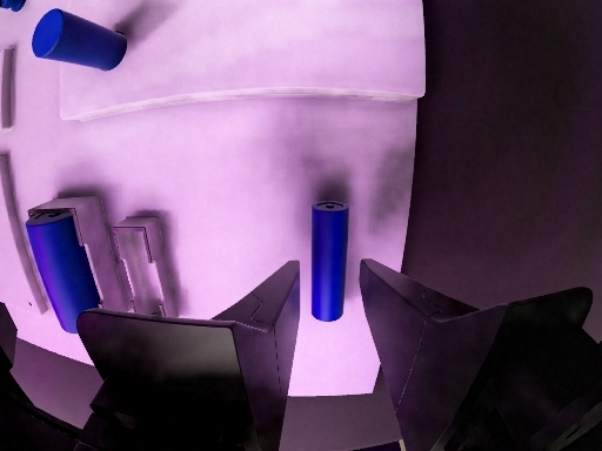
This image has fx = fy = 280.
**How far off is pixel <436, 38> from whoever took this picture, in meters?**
0.094 m or so.

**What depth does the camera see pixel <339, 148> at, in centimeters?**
I'd say 10.6 cm.

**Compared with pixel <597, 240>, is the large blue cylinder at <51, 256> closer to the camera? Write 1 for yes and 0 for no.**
1

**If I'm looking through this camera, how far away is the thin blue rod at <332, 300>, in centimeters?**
11.2 cm or so.

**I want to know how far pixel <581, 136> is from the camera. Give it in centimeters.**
10.4 cm.

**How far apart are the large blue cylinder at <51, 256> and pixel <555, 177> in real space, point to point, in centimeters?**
approx 25.8 cm

